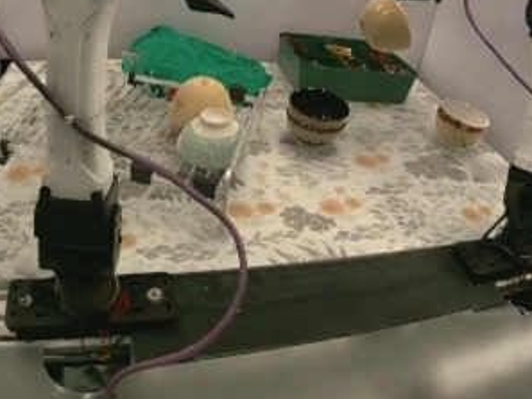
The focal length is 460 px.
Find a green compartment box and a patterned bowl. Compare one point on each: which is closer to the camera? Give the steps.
Green compartment box: pixel (389, 88), depth: about 108.3 cm
Patterned bowl: pixel (305, 138), depth: about 81.8 cm
Compare the depths: 81.8 < 108.3
Answer: patterned bowl
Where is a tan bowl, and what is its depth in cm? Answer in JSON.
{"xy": [389, 29], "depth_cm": 78.5}
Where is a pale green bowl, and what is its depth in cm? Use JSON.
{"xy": [206, 142], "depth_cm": 65.4}
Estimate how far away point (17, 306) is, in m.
0.423
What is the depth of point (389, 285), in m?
0.616
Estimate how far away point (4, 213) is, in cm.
54.9
